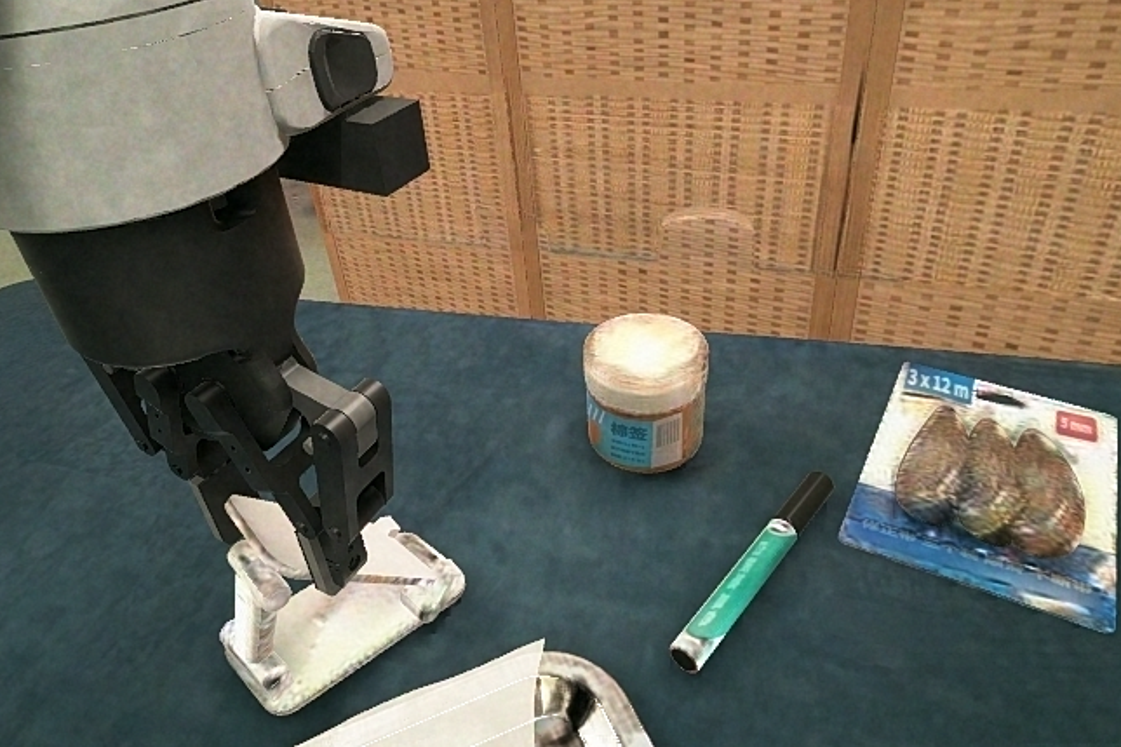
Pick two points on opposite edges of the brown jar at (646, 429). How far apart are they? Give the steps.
Actual span ≈ 7.0 cm
Endpoints: (588, 428), (703, 430)
Apparent span = √((703 - 588)² + (430 - 428)²) = 115 px
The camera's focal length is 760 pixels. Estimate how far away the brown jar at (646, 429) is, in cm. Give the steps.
Distance from the camera = focal length · actual span / apparent span = 760 · 7.0 / 115 = 46.3 cm
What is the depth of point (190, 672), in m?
0.37
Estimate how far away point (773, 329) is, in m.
1.11
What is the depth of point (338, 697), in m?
0.36
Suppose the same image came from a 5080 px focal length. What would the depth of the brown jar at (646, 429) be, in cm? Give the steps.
Distance from the camera = focal length · actual span / apparent span = 5080 · 7.0 / 115 = 309.2 cm
